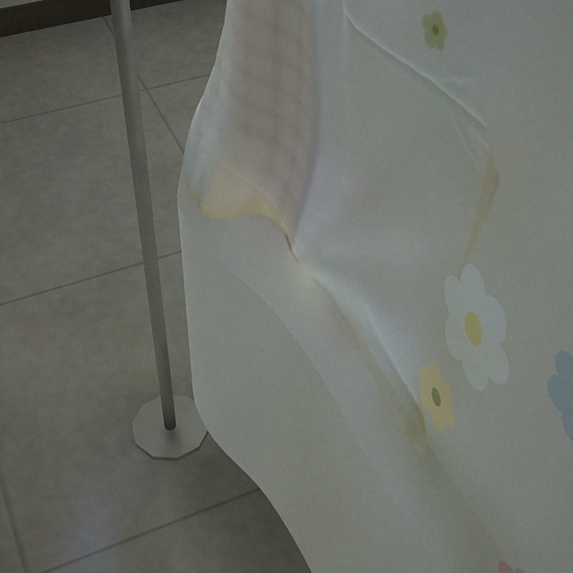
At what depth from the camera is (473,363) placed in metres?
0.644

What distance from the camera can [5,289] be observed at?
184.4 centimetres

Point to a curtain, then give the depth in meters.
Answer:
(206,159), 1.010 meters

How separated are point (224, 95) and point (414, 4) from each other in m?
0.376

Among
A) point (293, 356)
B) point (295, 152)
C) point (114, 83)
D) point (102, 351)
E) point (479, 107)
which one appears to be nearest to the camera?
point (479, 107)

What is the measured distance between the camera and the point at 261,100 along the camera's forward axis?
2.896 ft

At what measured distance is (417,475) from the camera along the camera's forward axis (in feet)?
2.563

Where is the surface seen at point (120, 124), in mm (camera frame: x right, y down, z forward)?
(-415, -404, 2230)

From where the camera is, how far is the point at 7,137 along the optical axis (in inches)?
85.95

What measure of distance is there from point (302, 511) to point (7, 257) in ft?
3.342

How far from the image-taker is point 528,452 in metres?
0.605

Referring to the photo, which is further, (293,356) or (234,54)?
(293,356)

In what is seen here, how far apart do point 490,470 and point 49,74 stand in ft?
6.566

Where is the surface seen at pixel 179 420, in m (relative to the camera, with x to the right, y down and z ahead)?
(-0.195, 0.244, 1.623)

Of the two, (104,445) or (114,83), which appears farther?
(114,83)

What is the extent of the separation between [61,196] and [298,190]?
1275 millimetres

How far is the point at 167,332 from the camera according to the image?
177.8 cm

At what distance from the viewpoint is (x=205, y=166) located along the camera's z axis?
101.6cm
